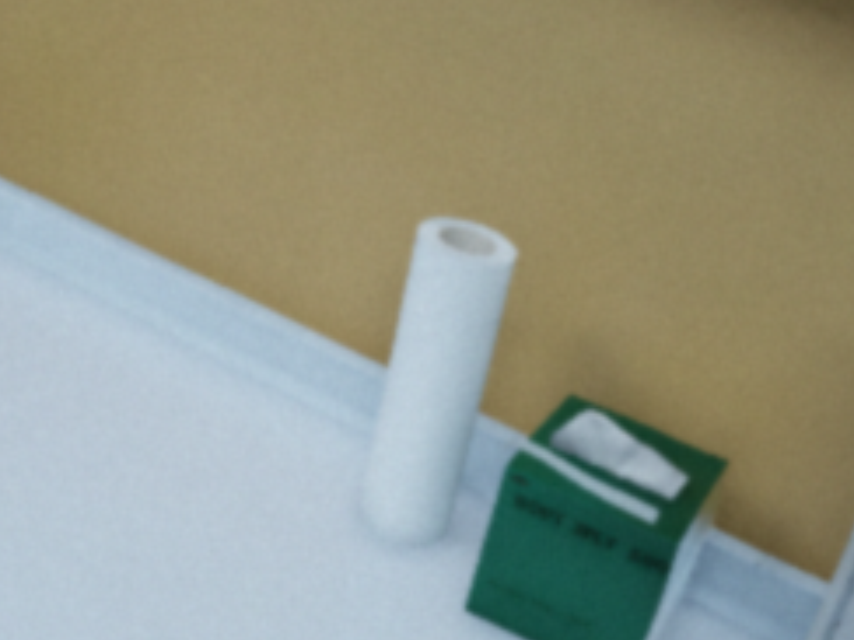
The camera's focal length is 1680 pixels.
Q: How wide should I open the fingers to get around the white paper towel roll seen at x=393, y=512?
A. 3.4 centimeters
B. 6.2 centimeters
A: B. 6.2 centimeters
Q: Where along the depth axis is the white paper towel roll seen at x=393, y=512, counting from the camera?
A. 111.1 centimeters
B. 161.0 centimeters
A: A. 111.1 centimeters
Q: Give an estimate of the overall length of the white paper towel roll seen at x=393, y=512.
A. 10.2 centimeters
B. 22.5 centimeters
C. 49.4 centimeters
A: B. 22.5 centimeters
